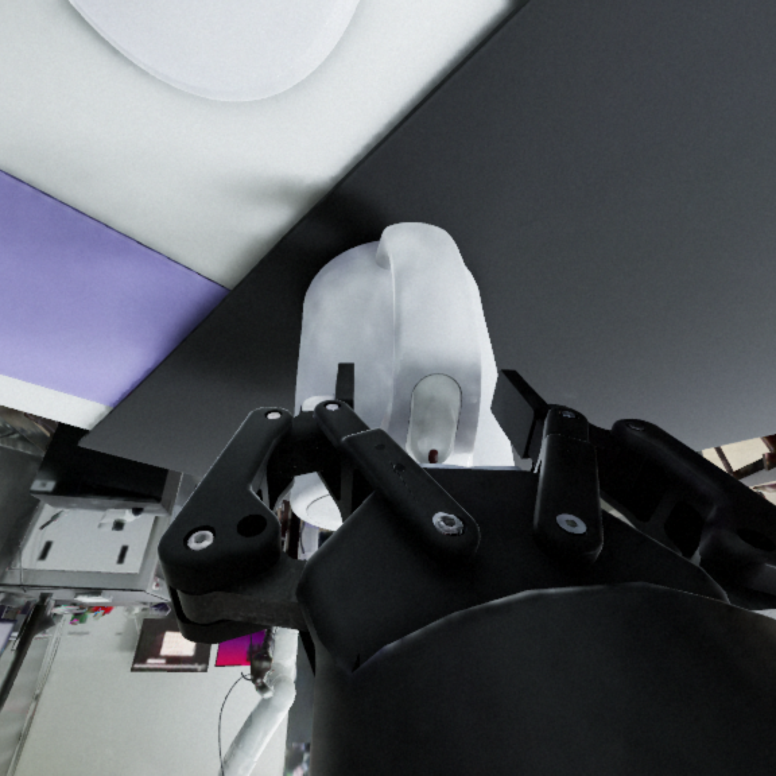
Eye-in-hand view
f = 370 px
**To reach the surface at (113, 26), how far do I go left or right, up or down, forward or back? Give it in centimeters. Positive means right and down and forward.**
[-12.9, -13.7, 4.5]

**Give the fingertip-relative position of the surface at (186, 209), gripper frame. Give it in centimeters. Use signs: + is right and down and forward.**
[-13.8, -6.9, 10.5]

